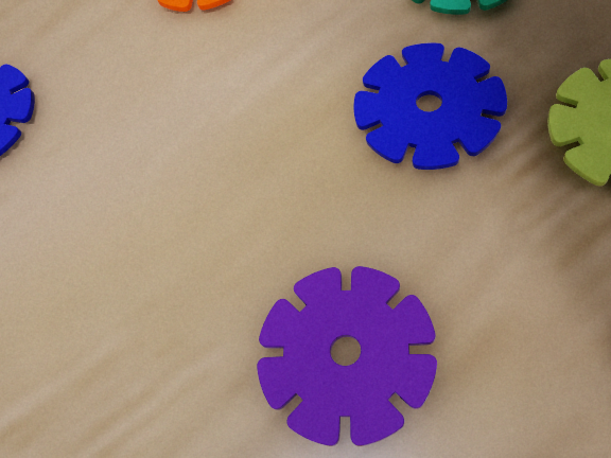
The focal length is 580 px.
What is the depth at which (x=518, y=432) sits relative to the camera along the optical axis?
96 millimetres

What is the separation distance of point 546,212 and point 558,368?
3.1cm

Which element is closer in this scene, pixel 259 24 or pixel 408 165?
pixel 408 165

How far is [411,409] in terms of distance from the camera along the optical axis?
101 mm

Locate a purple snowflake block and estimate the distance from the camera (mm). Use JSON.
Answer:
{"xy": [312, 329], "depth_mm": 108}

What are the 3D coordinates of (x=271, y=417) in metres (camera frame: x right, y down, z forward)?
(-0.006, 0.034, 0.105)

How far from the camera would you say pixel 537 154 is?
0.118m

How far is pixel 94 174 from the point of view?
13.7 centimetres

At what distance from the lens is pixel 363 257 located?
115 mm

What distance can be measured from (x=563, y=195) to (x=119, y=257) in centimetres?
9.3

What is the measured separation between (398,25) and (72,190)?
8.6 cm

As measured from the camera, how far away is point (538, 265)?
0.108 meters

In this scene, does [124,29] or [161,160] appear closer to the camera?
[161,160]

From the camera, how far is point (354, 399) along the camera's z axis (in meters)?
0.101

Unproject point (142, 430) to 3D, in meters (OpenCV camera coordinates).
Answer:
(-0.030, 0.037, 0.109)

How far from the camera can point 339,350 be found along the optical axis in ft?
0.355

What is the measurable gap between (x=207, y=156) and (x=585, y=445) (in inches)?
3.73

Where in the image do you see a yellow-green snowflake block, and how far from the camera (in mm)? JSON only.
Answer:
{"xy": [594, 110], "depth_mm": 117}
